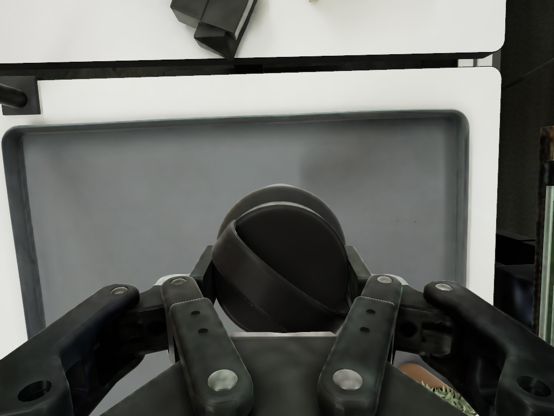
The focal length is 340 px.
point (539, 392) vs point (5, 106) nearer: Point (539, 392)
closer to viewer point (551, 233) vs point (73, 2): Point (73, 2)
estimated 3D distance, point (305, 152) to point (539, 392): 42 centimeters
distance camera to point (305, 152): 47 centimeters
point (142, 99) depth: 47 centimeters
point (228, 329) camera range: 50 centimeters
